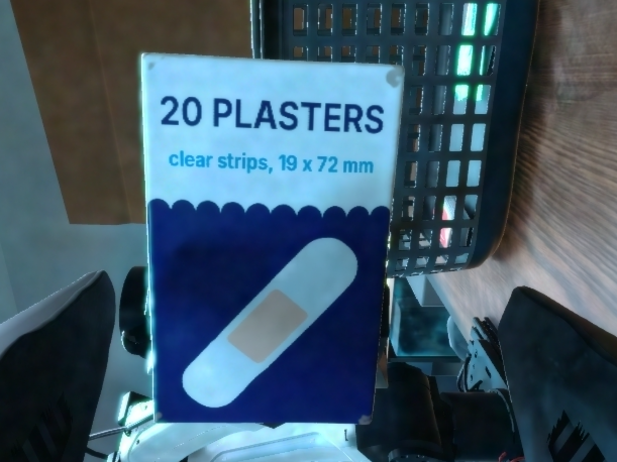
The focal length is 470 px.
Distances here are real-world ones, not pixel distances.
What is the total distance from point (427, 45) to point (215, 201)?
0.394 meters

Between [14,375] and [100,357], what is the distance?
1.34 inches

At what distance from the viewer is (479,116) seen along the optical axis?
478 millimetres

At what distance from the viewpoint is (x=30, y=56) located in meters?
0.860

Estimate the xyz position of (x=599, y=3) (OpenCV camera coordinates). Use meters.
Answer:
(0.227, -0.178, 0.385)

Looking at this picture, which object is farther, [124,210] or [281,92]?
[124,210]

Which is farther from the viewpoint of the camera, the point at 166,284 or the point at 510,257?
the point at 510,257

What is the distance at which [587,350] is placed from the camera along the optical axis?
82 mm

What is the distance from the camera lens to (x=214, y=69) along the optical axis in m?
0.114

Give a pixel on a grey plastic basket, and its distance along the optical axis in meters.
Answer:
(473, 157), 0.489 meters

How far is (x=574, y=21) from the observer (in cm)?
41.8

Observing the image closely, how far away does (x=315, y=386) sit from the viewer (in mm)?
135

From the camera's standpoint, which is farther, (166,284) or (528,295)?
(166,284)

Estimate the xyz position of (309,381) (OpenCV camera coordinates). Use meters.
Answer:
(0.000, 0.044, 0.134)

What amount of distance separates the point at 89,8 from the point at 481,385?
873 millimetres

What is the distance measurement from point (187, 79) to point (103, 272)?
51mm

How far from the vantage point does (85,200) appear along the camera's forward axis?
39.43 inches

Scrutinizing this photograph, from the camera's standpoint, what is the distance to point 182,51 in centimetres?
86.1
